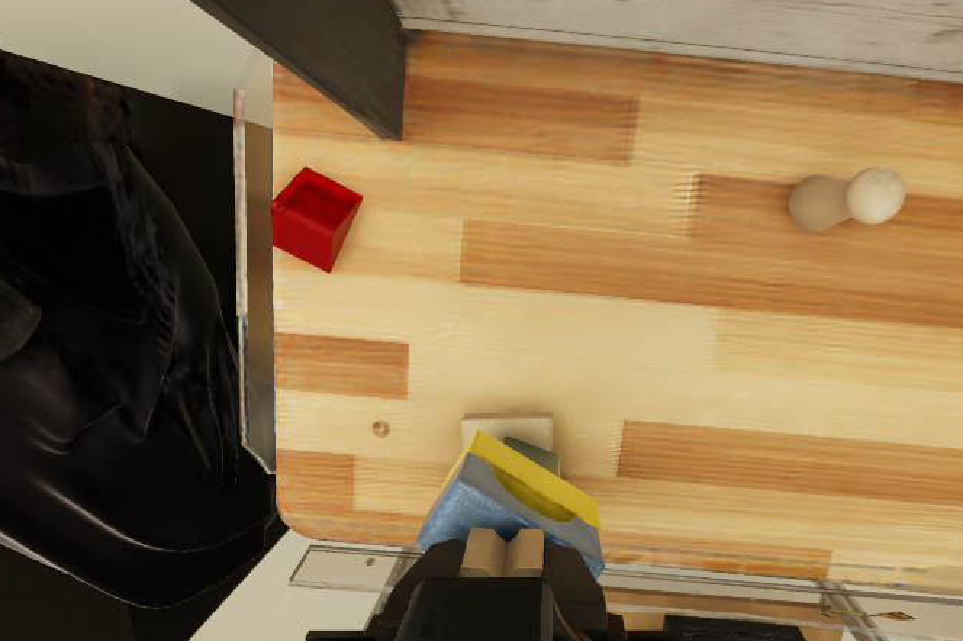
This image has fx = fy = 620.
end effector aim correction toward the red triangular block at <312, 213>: left 8.9 centimeters and up 11.6 centimeters
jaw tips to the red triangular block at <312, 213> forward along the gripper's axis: 9.6 centimeters
